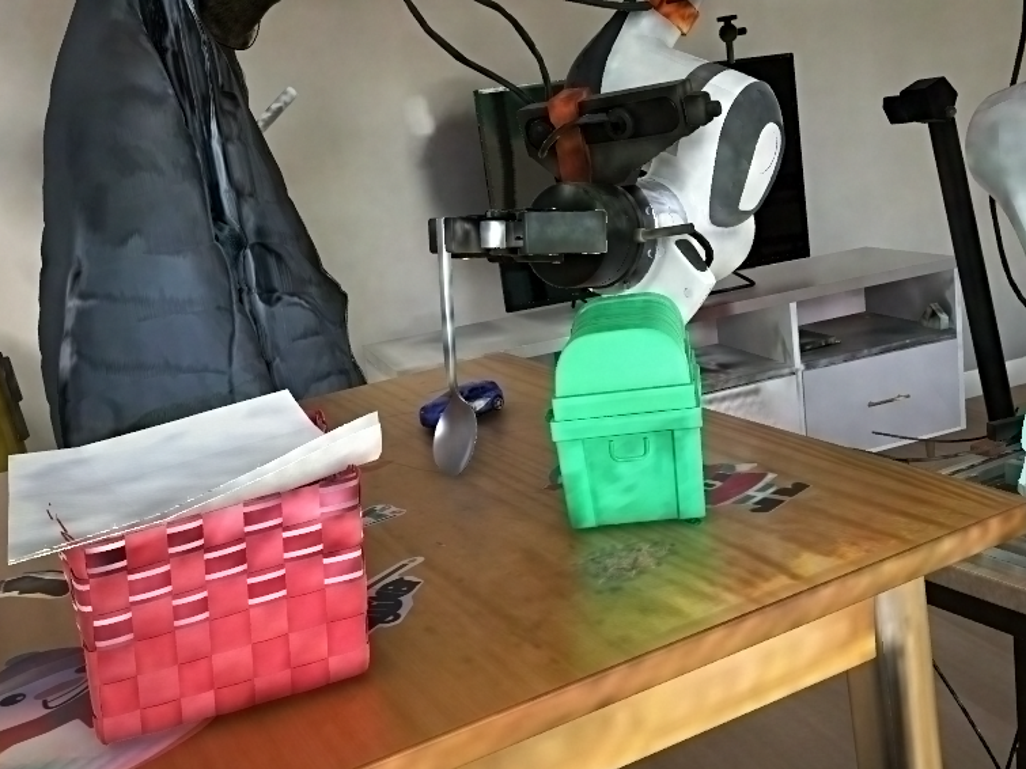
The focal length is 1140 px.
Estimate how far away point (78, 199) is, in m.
1.222
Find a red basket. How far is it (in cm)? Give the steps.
Pixel: (299, 563)
Edge pixels: (83, 647), (365, 567)
Size in pixels = √((365 − 83)² + (647 − 567)²) = 293 px
True size ≈ 10.8 cm
Depth = focal length × true size ÷ size in pixels = 1140 × 10.8 ÷ 293 = 42.0 cm
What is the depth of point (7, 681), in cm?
51.7
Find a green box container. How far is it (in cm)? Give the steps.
Pixel: (602, 402)
Edge pixels: (545, 416), (701, 402)
Size in pixels = √((701 − 545)² + (416 − 402)²) = 157 px
True size ≈ 8.1 cm
Depth = focal length × true size ÷ size in pixels = 1140 × 8.1 ÷ 157 = 58.8 cm
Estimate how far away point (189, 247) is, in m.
1.200
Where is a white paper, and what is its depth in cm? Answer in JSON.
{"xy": [190, 451], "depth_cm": 51.9}
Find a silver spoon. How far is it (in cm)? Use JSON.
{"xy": [447, 450], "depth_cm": 73.4}
